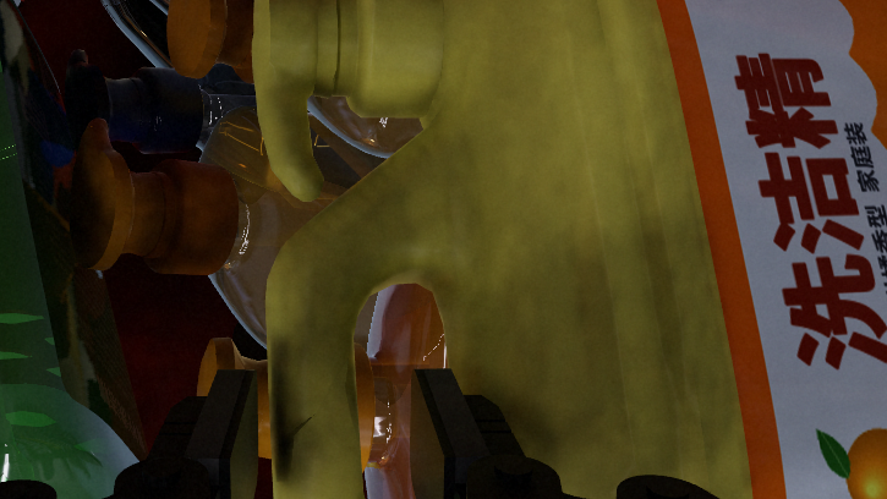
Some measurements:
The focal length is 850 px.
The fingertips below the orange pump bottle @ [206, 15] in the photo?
Yep.
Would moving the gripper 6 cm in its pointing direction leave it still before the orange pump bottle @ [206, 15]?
Yep
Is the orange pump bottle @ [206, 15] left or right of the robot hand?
Relative to the end effector, the orange pump bottle @ [206, 15] falls on the left.
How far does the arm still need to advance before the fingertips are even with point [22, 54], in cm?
To be level with point [22, 54], the gripper must still advance 16.1 cm.
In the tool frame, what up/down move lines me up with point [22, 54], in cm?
In the gripper's own frame, the vertical correction needed to align with point [22, 54] is 6.5 cm up.
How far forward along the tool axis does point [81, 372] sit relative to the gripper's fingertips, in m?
For the fingertips to be even with point [81, 372], the arm must advance 0.061 m.
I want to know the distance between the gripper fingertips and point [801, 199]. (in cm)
The straight-line distance between the gripper tips and point [801, 199] is 9.3 cm.
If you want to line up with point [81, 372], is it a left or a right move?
Aligning the TCP with point [81, 372] requires a shift to the left.
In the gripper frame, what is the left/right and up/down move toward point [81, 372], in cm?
Aligning the claw with point [81, 372] in gripper coordinates takes 6.2 cm left and 1.2 cm down.
